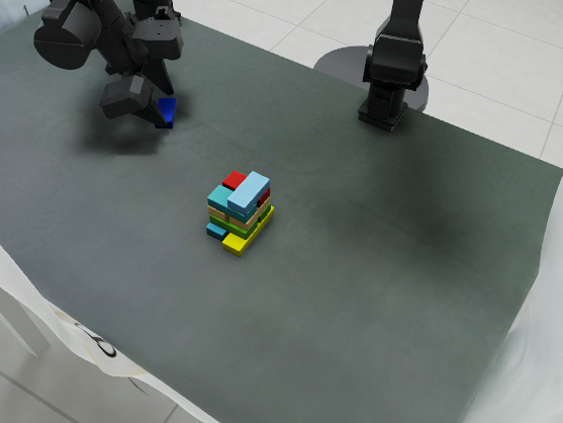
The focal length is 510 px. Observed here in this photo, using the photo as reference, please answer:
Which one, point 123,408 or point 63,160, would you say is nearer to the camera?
point 63,160

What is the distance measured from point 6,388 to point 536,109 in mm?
2070

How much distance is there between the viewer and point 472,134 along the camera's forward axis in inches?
32.05

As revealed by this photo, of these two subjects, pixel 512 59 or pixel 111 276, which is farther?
pixel 512 59

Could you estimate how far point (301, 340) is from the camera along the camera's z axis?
0.579 metres

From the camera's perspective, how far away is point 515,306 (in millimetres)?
612

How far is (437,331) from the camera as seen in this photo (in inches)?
23.16

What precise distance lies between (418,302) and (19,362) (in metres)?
1.118

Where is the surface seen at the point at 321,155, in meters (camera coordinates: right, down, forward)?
(0.064, -0.085, 0.771)

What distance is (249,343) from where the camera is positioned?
1.889 ft

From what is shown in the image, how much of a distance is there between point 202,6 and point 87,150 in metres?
1.876

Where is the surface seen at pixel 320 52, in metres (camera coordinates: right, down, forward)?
(0.180, -0.700, 2.233)

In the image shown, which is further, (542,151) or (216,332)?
(542,151)

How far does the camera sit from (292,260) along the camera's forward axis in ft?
2.127

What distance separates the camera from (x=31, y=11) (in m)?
0.977

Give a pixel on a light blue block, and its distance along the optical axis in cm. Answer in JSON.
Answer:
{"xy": [247, 196], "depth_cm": 60.9}

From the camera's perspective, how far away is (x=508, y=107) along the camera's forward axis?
2.039 meters

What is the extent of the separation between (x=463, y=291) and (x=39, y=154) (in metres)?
0.614
